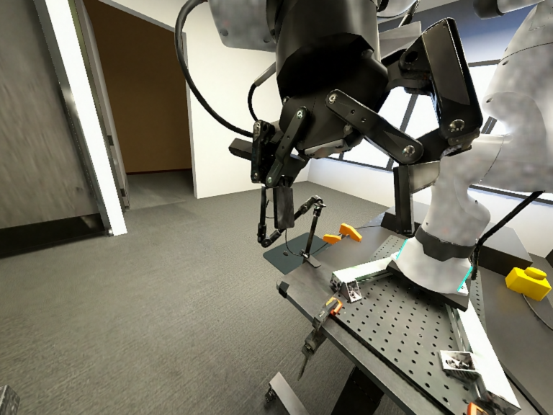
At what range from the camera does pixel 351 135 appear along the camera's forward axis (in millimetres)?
116

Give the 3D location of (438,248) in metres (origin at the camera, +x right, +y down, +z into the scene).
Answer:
(0.411, 0.103, 0.449)

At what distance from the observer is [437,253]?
45.2 centimetres

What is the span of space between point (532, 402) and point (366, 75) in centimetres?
63.6

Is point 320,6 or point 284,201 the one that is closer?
point 320,6

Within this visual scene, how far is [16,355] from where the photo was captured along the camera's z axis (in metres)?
0.899

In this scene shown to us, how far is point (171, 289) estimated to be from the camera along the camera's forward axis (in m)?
1.343

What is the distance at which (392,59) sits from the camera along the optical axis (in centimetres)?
16.2

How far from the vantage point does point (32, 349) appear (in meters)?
0.927

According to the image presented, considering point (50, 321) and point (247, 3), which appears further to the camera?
point (50, 321)

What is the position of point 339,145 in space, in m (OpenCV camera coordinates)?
(0.043, -0.043, 0.121)

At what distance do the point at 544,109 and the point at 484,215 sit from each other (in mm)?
212

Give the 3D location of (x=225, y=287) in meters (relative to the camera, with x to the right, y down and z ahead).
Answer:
(-0.407, 0.643, 1.416)

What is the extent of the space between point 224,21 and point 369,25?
111 millimetres

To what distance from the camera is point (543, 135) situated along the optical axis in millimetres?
321

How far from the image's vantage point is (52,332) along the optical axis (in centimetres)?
100.7

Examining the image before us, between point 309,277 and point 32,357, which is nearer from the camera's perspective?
point 309,277

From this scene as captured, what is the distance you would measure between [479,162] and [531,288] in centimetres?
56.6

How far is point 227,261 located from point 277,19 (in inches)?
69.09

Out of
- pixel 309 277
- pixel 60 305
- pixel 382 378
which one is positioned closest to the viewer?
pixel 382 378

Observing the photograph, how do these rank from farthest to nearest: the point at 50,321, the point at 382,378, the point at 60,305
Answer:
the point at 60,305, the point at 50,321, the point at 382,378

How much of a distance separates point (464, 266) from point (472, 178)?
0.225m

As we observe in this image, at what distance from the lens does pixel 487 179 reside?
37.9cm
